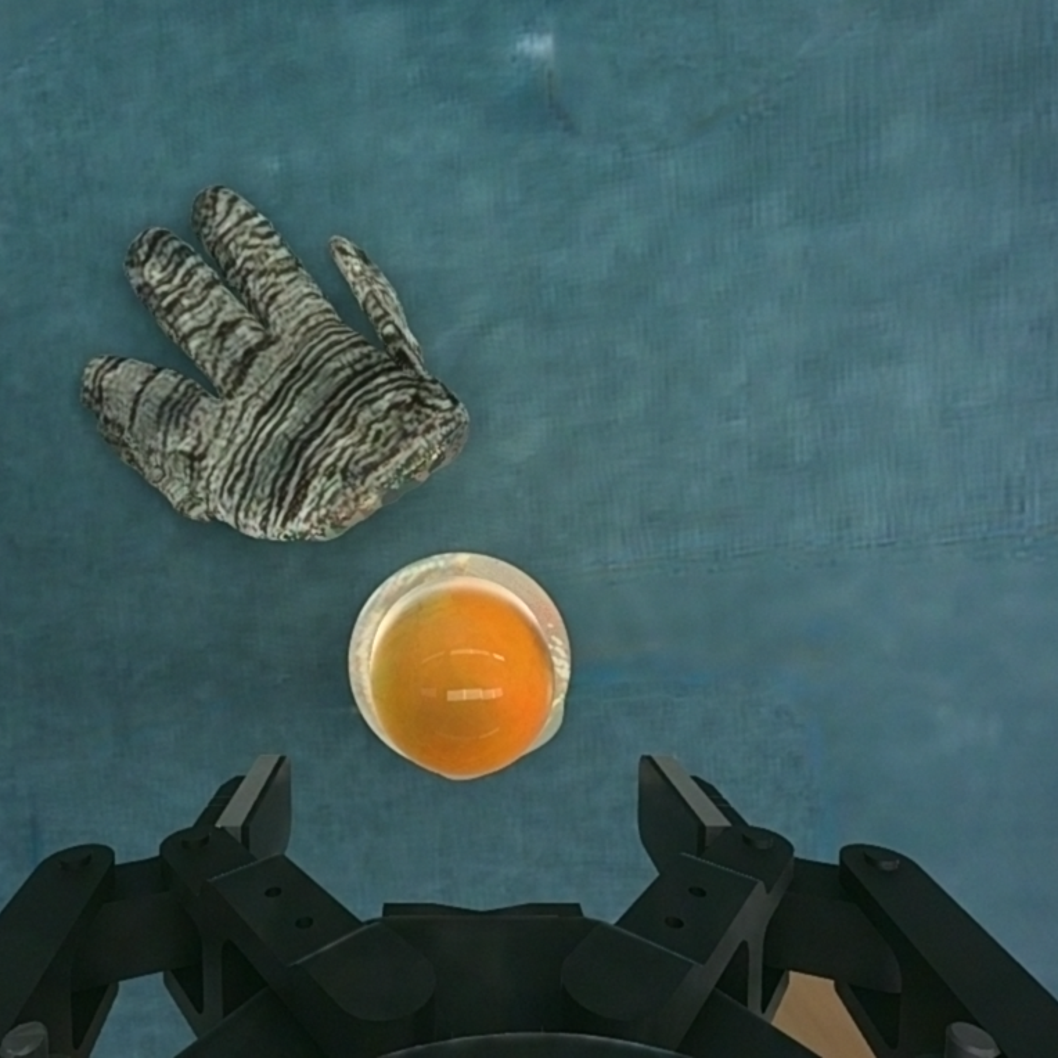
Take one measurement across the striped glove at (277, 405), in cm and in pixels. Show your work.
Actual size ≈ 13.7 cm
Edges: (152, 227), (358, 521)
Size in the image = √((358 - 152)² + (521 - 227)²) = 359 px
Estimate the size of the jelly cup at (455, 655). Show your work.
Actual size ≈ 8.7 cm
Edges: (405, 566), (515, 760)
Size in the image = √((515 - 405)² + (760 - 566)²) = 223 px
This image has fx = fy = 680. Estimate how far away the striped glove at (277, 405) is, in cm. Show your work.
Distance from the camera = focal length × actual size / size in the image = 680 × 13.7 / 359 = 25.9 cm
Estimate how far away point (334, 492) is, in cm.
24.3
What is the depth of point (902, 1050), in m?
0.098
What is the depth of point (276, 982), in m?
0.086
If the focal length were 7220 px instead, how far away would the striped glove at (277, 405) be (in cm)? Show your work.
Distance from the camera = focal length × actual size / size in the image = 7220 × 13.7 / 359 = 275.5 cm
